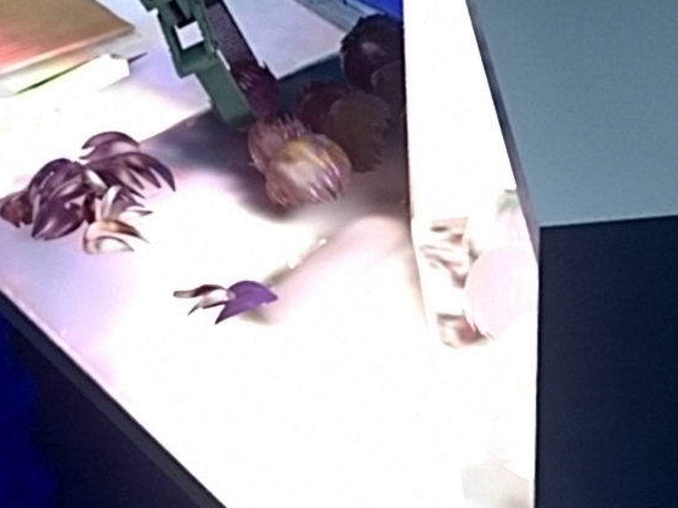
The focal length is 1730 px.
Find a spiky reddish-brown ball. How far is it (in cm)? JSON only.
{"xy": [289, 173], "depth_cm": 131.1}
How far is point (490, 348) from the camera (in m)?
1.167
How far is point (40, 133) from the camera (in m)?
1.479
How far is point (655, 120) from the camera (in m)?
0.678
